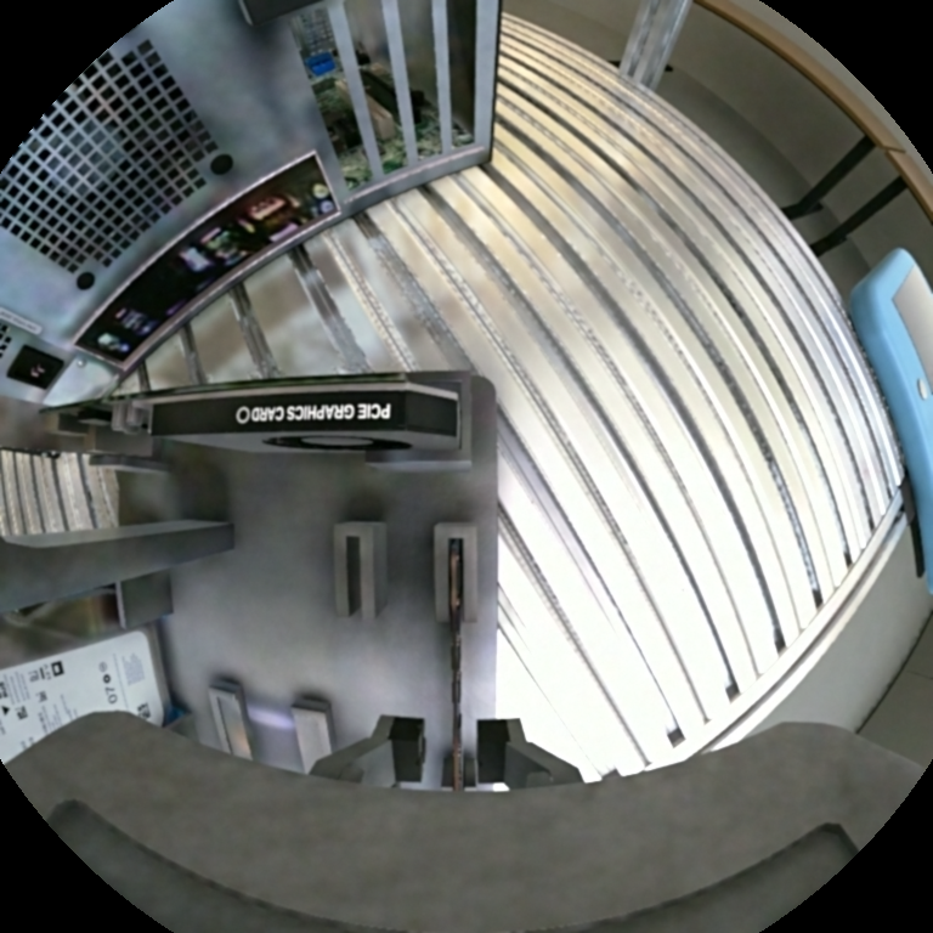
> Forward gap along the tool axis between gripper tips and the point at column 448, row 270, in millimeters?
Approx. 44 millimeters
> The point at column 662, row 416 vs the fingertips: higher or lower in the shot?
Higher
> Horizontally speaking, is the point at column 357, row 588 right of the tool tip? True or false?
False
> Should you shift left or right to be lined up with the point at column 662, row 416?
Right
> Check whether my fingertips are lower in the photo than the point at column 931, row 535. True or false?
True
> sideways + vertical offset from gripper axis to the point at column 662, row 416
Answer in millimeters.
Right: 97 millimeters; up: 119 millimeters
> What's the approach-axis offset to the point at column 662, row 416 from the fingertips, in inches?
Approx. 1.7 inches
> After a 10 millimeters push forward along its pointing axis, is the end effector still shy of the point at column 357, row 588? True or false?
True
